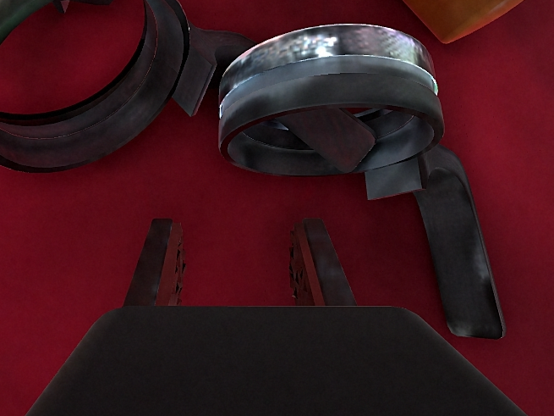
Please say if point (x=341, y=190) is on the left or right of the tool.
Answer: Going by the photo, right.
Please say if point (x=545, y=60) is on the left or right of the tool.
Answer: Going by the photo, right.
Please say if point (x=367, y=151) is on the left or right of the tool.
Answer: Going by the photo, right.
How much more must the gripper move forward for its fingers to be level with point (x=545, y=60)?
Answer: 12.8 centimeters more.
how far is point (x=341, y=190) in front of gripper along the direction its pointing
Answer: 6.1 centimeters.
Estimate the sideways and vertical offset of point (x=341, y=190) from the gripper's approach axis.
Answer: You'd move 4.6 centimeters right and 1.9 centimeters down.
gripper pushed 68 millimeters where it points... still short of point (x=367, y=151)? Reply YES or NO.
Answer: NO
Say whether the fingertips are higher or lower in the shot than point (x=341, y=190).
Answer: In the shot, the fingertips appear lower than point (x=341, y=190).
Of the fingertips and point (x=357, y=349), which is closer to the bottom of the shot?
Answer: Point (x=357, y=349) is nearer the bottom of the shot than the fingertips.
